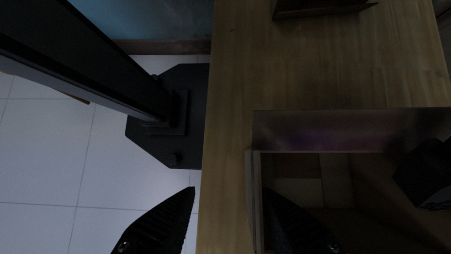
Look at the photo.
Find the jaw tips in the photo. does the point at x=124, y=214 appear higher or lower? Lower
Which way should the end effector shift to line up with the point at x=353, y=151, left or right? Right
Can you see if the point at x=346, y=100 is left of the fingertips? Nope
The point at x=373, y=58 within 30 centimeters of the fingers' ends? Nope
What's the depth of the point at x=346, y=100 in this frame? 26.8 centimeters
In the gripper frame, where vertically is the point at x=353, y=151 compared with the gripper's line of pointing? Up by 2.3 centimeters
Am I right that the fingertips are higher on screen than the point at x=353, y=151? Nope
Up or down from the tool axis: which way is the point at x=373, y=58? Up
